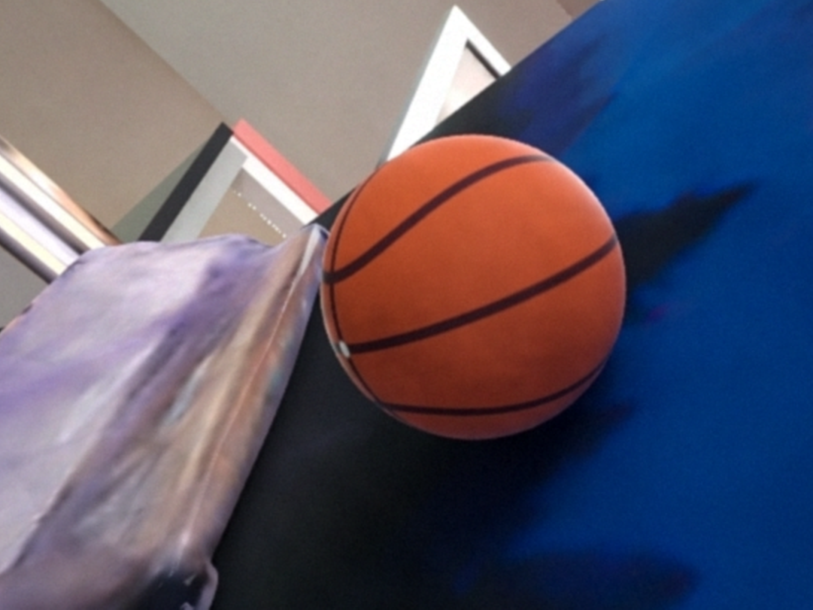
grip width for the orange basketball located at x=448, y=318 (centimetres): 5.6
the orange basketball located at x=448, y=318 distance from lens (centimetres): 14.6
